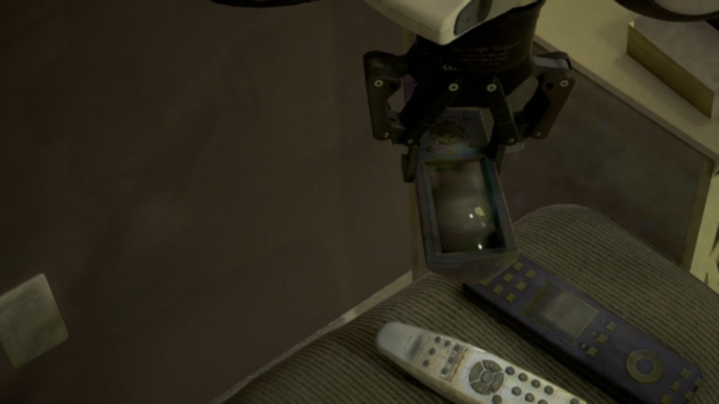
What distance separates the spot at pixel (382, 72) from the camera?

about 31.4 inches

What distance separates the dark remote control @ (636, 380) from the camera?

about 36.5 inches

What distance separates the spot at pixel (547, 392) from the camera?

about 35.7 inches

